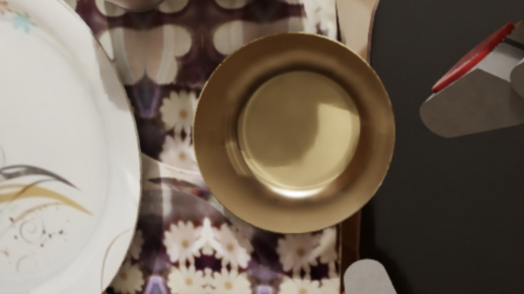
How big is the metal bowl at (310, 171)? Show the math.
Actual span ≈ 12.6 cm
Edge pixels: (293, 31), (293, 234)
Span in the image = 234 - 31 = 203 px
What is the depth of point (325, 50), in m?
0.354
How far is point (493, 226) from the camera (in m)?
0.527
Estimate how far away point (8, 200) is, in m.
0.471
